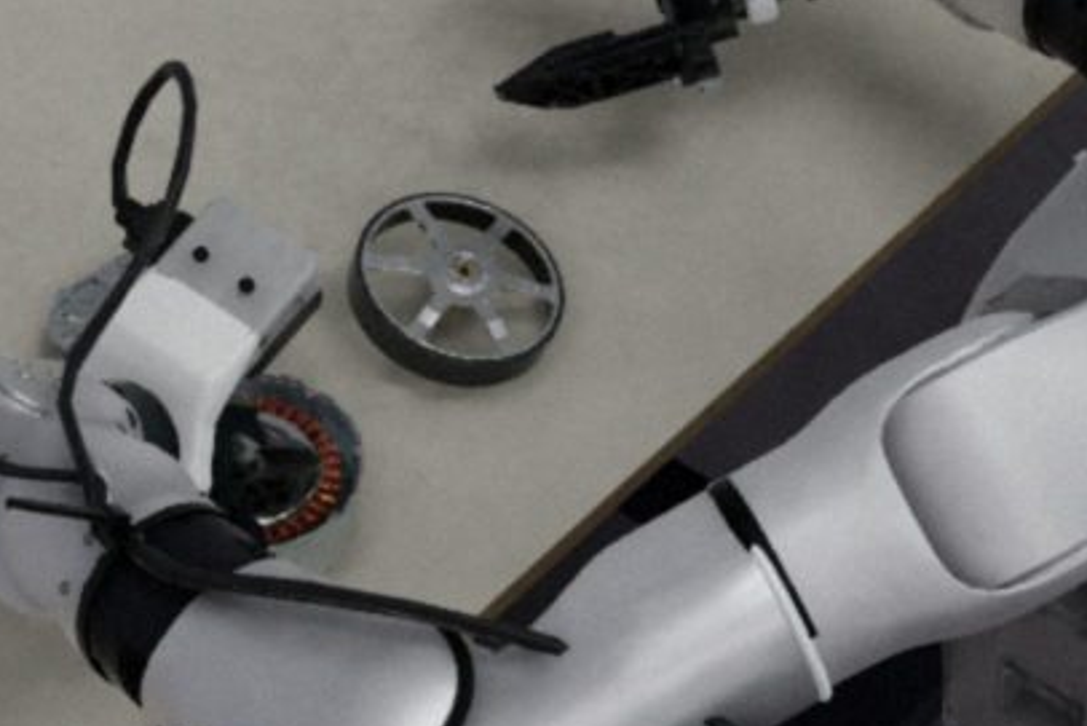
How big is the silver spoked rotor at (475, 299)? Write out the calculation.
Real size ≈ 8.4 cm
Edges: (359, 241), (551, 338)
Size in the image = √((551 - 359)² + (338 - 241)²) = 215 px
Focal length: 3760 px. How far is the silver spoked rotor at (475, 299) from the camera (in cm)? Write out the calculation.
Depth = focal length · real size / size in the image = 3760 · 8.4 / 215 = 146.9 cm
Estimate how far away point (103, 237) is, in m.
1.528
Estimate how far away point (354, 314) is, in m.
1.471
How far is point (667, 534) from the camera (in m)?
1.049
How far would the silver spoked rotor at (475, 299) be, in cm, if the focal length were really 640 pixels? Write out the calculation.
Depth = focal length · real size / size in the image = 640 · 8.4 / 215 = 25.0 cm
